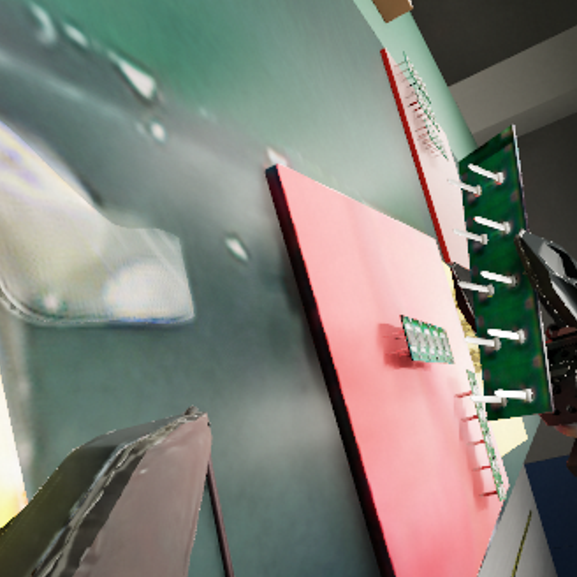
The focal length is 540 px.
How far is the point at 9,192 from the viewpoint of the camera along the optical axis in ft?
0.677

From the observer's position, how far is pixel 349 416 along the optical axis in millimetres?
356

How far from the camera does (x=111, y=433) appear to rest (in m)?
0.086

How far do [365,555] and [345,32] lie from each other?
2.260 feet

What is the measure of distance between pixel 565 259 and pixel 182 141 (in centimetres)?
21.6

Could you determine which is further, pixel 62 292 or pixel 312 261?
pixel 312 261

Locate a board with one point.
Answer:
(498, 287)

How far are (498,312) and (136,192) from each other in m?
0.189

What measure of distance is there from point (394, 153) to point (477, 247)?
554 millimetres

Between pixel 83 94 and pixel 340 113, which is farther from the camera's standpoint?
pixel 340 113

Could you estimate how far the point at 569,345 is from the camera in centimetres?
28.5

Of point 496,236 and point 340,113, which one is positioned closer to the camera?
point 496,236

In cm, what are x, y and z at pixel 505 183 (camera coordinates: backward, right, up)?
(-28.0, 11.9, 5.5)

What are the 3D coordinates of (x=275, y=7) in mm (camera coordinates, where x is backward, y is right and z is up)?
(-541, -5, 260)

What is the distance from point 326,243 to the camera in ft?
1.391

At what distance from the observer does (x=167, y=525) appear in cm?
8.0

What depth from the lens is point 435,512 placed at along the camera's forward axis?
435mm

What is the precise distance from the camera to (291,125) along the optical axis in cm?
47.5
